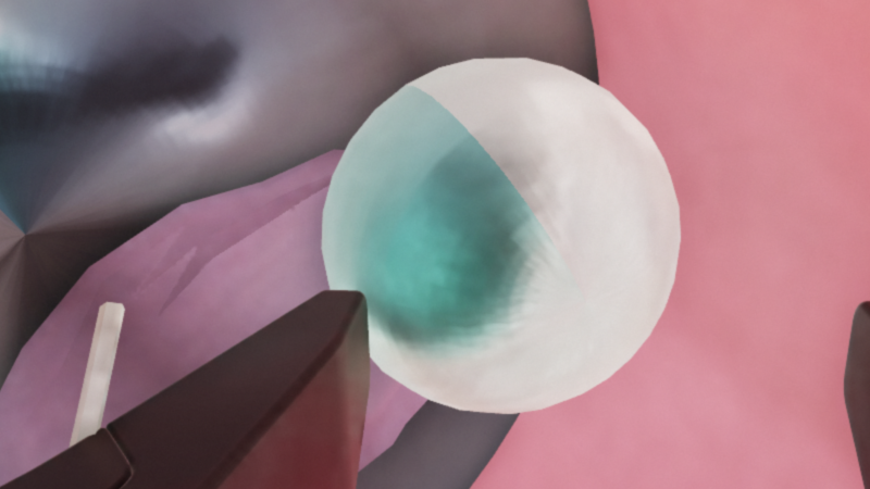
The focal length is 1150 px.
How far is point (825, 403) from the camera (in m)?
0.138
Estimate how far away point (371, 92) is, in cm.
15.2
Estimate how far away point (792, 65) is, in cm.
13.3
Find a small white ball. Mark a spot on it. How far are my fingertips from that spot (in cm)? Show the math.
Where the fingertips would meet: pixel (606, 348), depth ≈ 11.1 cm
Small white ball: pixel (475, 281), depth ≈ 11.5 cm
Ahead = object depth − fingertip depth = 11.5 − 11.1 = 0.4 cm
Right of the fingertips ≈ -1.3 cm
Down from the fingertips ≈ -0.6 cm
Total distance = √(ahead² + right² + down²) = √(0.4² + (-1.3)² + (-0.6)²) = 1.5 cm
